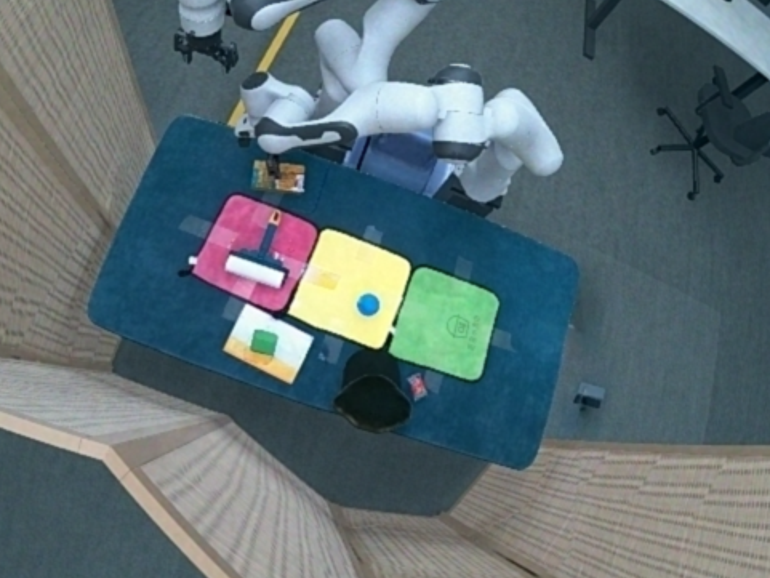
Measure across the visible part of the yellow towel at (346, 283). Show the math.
Real size ≈ 28.9 cm
Endpoints: (331, 333), (361, 238)
Apparent size = √((361 - 331)² + (333 - 238)²) = 100 px
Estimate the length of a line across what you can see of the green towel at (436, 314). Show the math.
Real size ≈ 34.9 cm
Endpoints: (409, 282), (485, 373)
Apparent size = √((485 - 409)² + (373 - 282)²) = 119 px
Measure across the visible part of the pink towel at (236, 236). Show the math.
Real size ≈ 38.0 cm
Endpoints: (185, 216), (307, 264)
Apparent size = √((307 - 185)² + (264 - 216)²) = 131 px
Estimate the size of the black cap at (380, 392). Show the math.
Real size ≈ 19.8 cm
Endpoints: (342, 379), (411, 404)
Apparent size = √((411 - 342)² + (404 - 379)²) = 73 px
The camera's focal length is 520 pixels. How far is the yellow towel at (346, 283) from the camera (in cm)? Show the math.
Depth = focal length × real size / apparent size = 520 × 28.9 / 100 = 150.3 cm
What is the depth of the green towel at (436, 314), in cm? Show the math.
Depth = focal length × real size / apparent size = 520 × 34.9 / 119 = 152.5 cm
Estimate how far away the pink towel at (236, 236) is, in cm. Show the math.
Depth = focal length × real size / apparent size = 520 × 38.0 / 131 = 150.8 cm
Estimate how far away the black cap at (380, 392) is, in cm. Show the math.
Depth = focal length × real size / apparent size = 520 × 19.8 / 73 = 141.0 cm
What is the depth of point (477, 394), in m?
1.455
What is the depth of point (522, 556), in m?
1.339
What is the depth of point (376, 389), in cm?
132.7
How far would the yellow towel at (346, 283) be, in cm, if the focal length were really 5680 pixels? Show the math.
Depth = focal length × real size / apparent size = 5680 × 28.9 / 100 = 1641.5 cm
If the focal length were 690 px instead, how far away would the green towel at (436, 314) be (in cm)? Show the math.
Depth = focal length × real size / apparent size = 690 × 34.9 / 119 = 202.4 cm
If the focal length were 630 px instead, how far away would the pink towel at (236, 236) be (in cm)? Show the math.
Depth = focal length × real size / apparent size = 630 × 38.0 / 131 = 182.7 cm
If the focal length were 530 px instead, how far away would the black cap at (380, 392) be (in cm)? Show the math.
Depth = focal length × real size / apparent size = 530 × 19.8 / 73 = 143.8 cm
